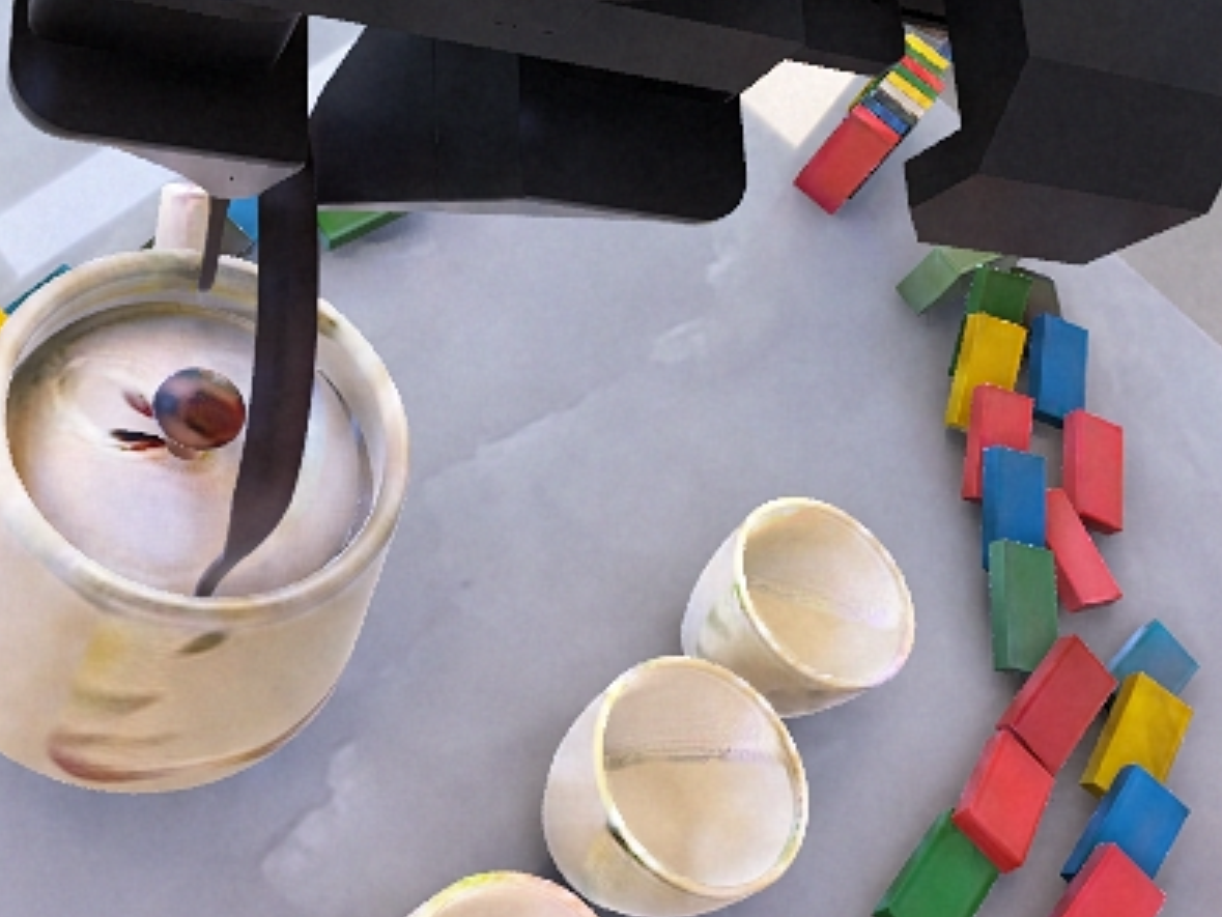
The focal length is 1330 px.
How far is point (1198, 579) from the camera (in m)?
0.503
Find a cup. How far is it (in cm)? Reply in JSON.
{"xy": [831, 632], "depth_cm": 39.9}
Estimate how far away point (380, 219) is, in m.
0.442
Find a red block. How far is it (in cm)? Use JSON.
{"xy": [999, 427], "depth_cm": 48.4}
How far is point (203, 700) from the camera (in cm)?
24.3
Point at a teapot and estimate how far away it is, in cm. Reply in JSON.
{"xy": [122, 694], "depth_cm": 23.8}
